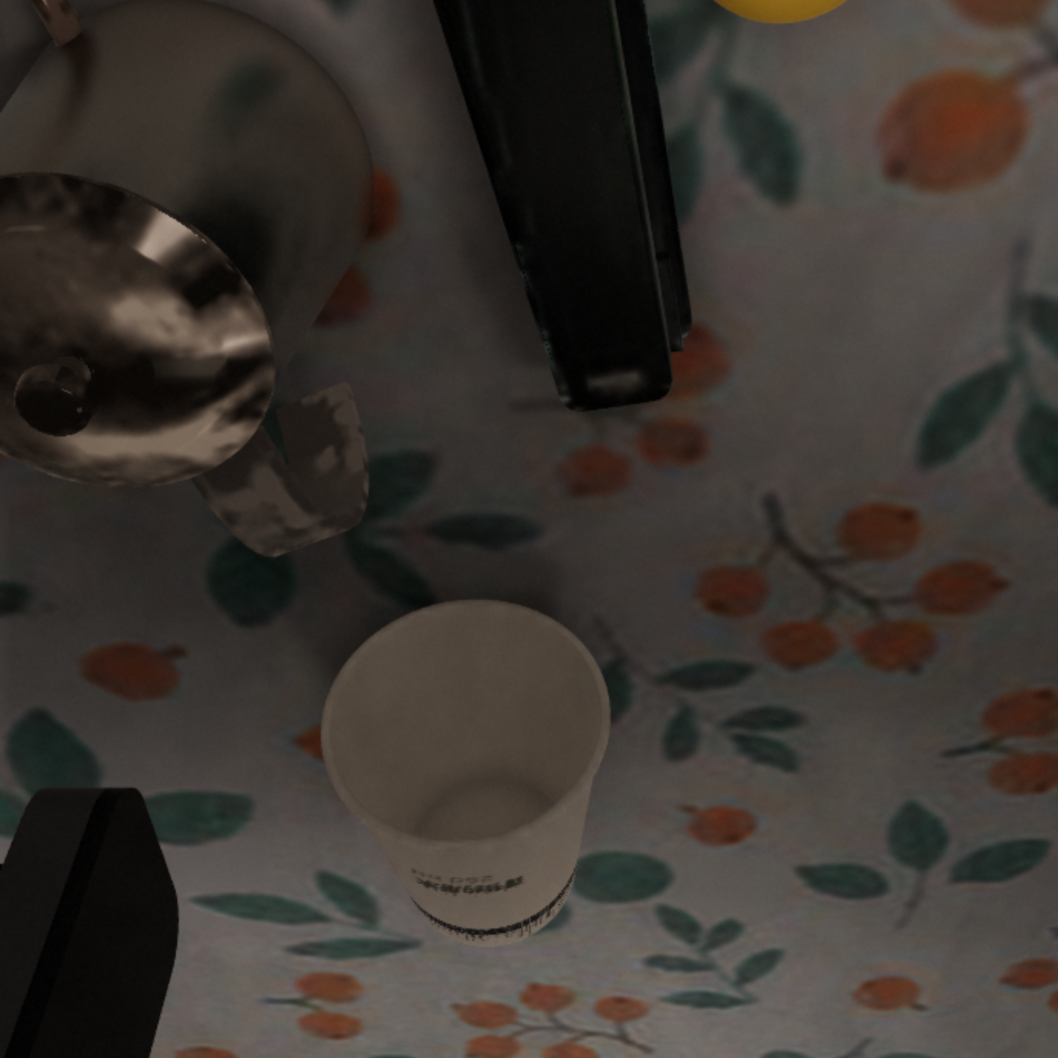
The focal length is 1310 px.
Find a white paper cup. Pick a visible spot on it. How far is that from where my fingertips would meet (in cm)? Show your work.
Where the fingertips would meet: at (674, 790), depth ~ 11.2 cm
White paper cup: at (457, 771), depth ~ 41.3 cm
Forward = object depth - fingertip depth = 41.3 - 11.2 = 30.1 cm
Right of the fingertips ~ -5.0 cm
Down from the fingertips ~ 6.8 cm
Total distance = sqrt(forward**2 + right**2 + down**2) = sqrt(30.1**2 + (-5.0)**2 + 6.8**2) = 31.3 cm
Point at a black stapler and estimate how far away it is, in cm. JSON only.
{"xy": [555, 8], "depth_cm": 22.1}
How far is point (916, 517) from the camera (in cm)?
34.7
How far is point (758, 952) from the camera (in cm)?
48.6
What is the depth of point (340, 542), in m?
0.354
